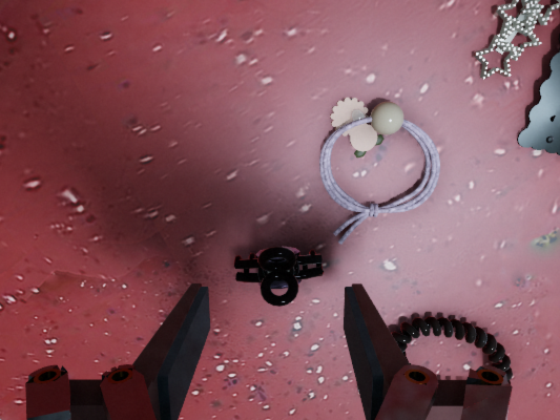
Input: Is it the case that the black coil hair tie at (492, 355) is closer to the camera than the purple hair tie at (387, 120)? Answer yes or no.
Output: no
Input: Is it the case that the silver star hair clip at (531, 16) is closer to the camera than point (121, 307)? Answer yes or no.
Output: yes
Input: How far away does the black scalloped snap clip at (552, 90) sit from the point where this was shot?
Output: 17.9 cm
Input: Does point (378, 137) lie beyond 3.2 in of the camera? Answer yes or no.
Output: yes
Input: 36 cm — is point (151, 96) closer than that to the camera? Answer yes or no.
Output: yes
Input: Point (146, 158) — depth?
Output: 19.5 cm
